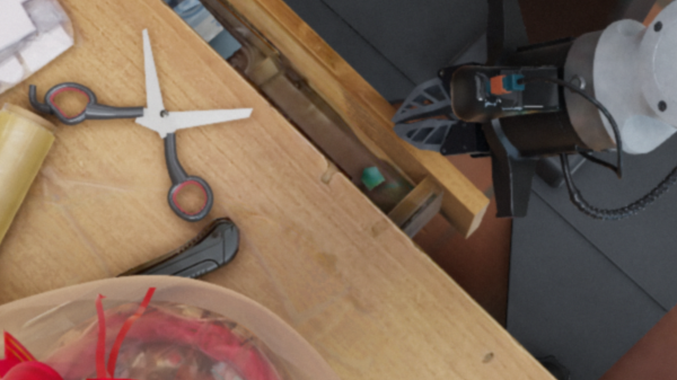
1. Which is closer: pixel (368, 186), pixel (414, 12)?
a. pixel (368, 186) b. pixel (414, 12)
a
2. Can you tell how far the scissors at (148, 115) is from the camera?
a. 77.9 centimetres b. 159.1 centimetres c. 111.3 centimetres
a
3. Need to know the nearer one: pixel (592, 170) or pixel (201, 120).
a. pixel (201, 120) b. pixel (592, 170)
a
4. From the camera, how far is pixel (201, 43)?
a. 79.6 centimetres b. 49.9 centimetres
a
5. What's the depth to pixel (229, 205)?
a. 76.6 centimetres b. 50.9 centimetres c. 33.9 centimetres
a
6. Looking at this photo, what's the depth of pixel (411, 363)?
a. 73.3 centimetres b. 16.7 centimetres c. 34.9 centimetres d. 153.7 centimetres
a
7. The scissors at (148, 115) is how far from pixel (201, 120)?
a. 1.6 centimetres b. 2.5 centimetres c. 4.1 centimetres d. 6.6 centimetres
c
